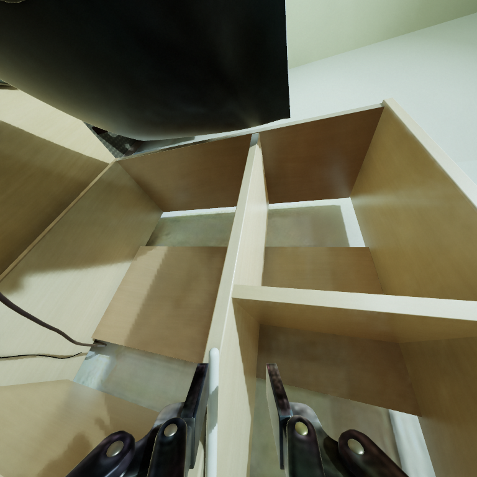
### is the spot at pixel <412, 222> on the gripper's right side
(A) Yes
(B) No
(A)

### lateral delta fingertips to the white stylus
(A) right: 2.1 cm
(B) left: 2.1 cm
(B)

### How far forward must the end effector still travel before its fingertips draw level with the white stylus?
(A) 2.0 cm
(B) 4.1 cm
(A)

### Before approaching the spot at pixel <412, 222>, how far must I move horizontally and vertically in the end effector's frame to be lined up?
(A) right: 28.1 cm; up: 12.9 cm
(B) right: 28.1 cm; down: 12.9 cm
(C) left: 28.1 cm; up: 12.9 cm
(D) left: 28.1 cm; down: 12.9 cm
(A)

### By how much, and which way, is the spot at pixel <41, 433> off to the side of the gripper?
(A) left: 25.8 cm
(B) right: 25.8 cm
(A)

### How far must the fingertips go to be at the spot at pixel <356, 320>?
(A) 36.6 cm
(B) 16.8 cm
(B)

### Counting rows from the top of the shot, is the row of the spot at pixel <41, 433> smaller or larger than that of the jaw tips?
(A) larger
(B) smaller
(A)

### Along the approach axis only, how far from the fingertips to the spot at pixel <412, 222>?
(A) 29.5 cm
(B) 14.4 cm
(B)

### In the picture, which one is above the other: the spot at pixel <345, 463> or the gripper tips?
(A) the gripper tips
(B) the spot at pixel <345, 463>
(A)

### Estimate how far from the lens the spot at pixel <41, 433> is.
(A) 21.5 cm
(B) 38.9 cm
(A)

